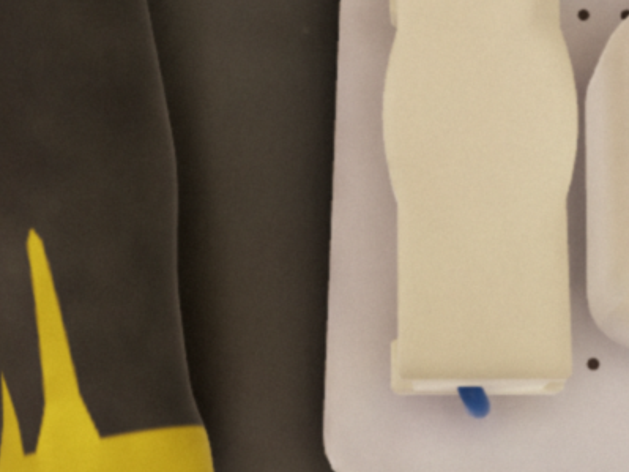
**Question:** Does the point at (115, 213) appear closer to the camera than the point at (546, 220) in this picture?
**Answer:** No.

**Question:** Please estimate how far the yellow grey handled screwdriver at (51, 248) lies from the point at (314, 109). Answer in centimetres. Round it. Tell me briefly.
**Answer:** approx 6 cm

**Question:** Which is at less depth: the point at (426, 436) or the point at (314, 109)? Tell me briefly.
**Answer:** The point at (426, 436) is the nearer one.

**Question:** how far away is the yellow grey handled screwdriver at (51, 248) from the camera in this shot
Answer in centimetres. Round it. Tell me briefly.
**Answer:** Close to 16 cm.

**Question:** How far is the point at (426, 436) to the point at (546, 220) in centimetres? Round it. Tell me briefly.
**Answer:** Approximately 5 cm.

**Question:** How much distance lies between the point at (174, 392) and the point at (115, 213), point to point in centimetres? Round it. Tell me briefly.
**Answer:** It comes to 3 cm.

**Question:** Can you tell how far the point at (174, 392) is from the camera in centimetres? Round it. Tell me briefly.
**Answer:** Somewhere near 17 cm.

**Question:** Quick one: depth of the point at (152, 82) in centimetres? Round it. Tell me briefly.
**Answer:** The camera is 18 cm from the point at (152, 82).

